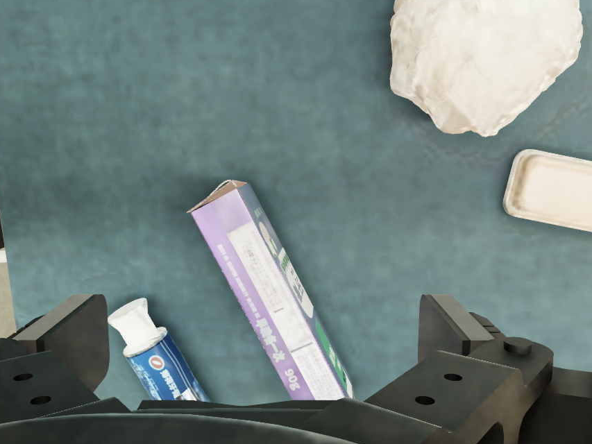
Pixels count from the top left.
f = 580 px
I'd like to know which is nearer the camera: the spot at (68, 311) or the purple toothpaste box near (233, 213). The spot at (68, 311)
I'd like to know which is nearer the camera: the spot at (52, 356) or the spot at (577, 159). The spot at (52, 356)
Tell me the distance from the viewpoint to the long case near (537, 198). About 0.419 m
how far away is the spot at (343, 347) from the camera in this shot About 0.463 m
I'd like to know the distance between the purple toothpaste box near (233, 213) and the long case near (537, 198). About 0.219 m
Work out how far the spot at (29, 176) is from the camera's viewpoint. About 0.442 m
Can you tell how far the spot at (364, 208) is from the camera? About 0.445 m
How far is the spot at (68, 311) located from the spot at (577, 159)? About 0.404 m
